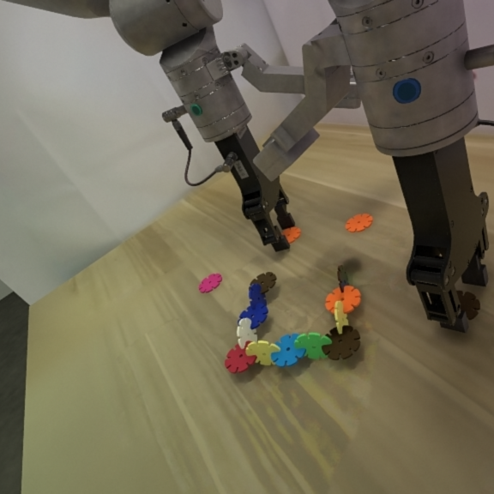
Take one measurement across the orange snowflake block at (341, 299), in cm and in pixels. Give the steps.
Physical size ~ 3.3 cm
Opposite edges: (325, 299), (361, 299)
Size in pixels = 361 - 325 = 36 px
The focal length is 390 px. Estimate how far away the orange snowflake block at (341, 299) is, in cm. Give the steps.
Distance from the camera = focal length * physical size / size in pixels = 390 * 3.3 / 36 = 35.8 cm
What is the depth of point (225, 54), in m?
0.355
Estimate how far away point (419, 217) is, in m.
0.242
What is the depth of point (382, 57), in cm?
17.8
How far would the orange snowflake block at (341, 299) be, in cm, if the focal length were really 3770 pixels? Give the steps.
Distance from the camera = focal length * physical size / size in pixels = 3770 * 3.3 / 36 = 345.6 cm
